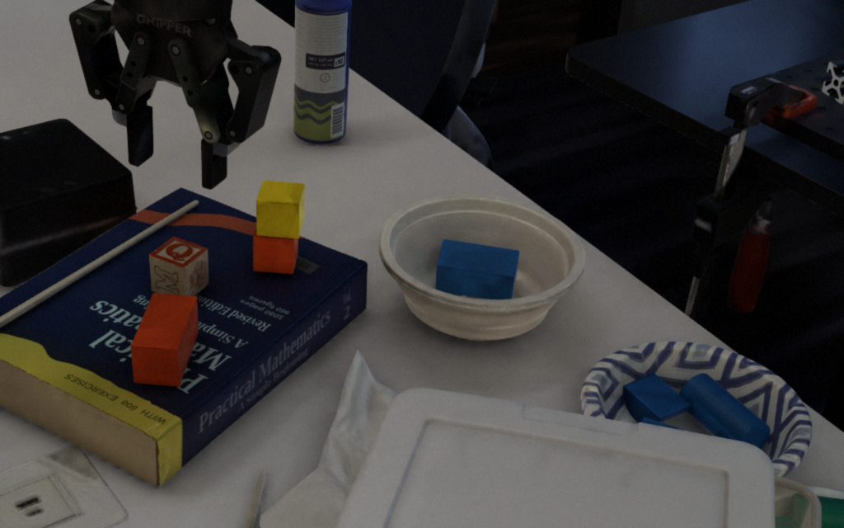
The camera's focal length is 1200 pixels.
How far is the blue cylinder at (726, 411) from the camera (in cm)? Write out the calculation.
Physical size ≈ 2.9 cm
Edges: (709, 432), (737, 399)
Size in the image = sqrt((737 - 709)^2 + (432 - 399)^2) = 43 px
Distance = focal length * physical size / size in the image = 1200 * 2.9 / 43 = 80.9 cm
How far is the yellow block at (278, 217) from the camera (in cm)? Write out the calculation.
Physical size ≈ 4.1 cm
Edges: (277, 237), (282, 181)
Size in the image = sqrt((282 - 277)^2 + (237 - 181)^2) = 56 px
Distance = focal length * physical size / size in the image = 1200 * 4.1 / 56 = 87.9 cm
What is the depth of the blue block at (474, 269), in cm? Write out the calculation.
Physical size ≈ 6.2 cm
Edges: (436, 264), (516, 276)
Size in the image = sqrt((516 - 436)^2 + (276 - 264)^2) = 81 px
Distance = focal length * physical size / size in the image = 1200 * 6.2 / 81 = 91.9 cm
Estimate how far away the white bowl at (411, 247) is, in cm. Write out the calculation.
Physical size ≈ 14.7 cm
Edges: (385, 267), (584, 267)
Size in the image = 584 - 385 = 199 px
Distance = focal length * physical size / size in the image = 1200 * 14.7 / 199 = 88.6 cm
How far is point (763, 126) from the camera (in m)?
0.909
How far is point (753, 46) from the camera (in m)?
1.045
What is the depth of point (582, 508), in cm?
58.2
